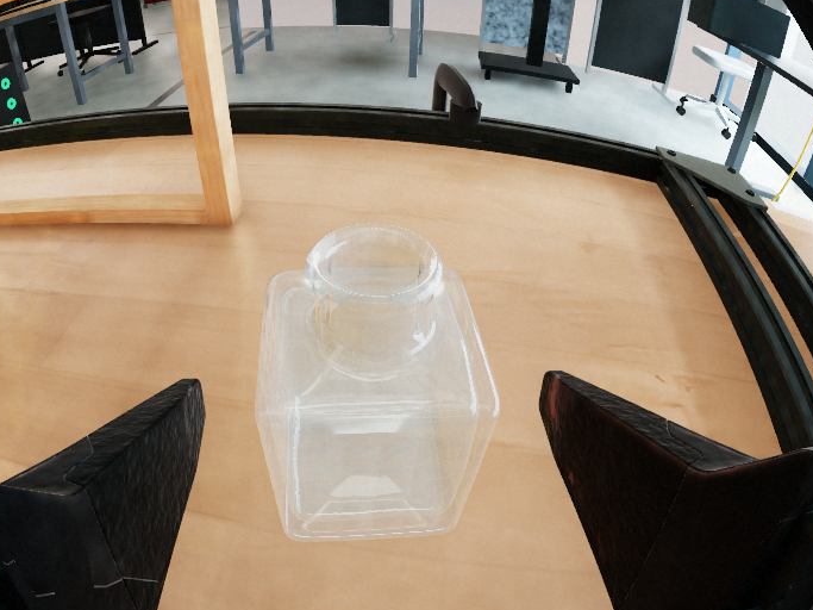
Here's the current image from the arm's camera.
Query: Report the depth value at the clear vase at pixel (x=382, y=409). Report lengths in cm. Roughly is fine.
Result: 11 centimetres.
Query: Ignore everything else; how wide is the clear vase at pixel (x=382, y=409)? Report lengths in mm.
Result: 52 millimetres.
